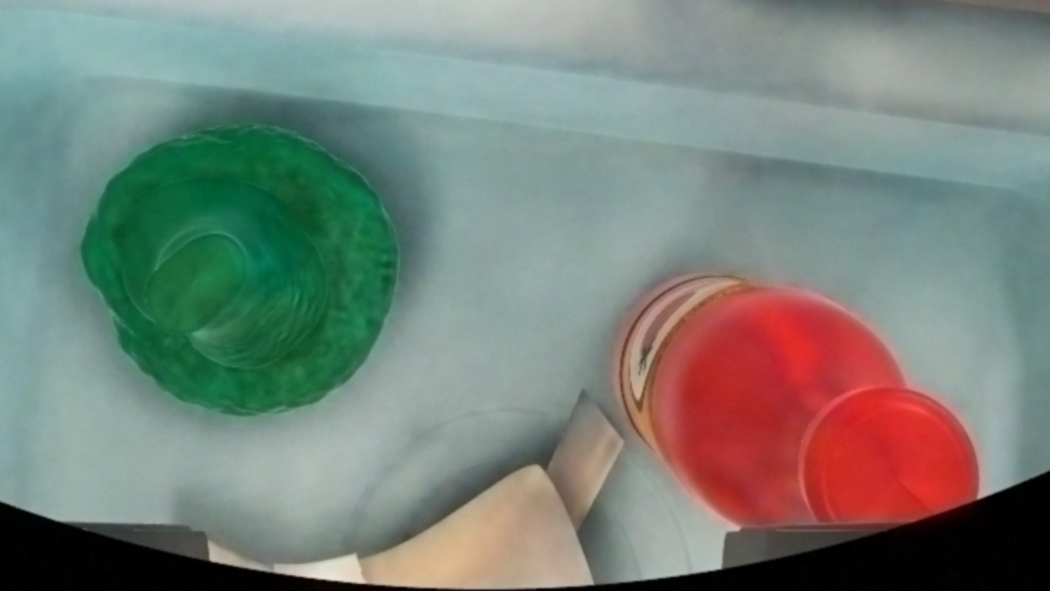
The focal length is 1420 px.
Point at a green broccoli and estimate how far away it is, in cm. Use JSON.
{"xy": [221, 248], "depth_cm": 19.9}
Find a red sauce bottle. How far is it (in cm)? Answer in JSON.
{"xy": [770, 422], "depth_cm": 16.5}
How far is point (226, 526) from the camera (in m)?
0.24
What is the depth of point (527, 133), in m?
0.25
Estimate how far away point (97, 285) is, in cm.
22.6
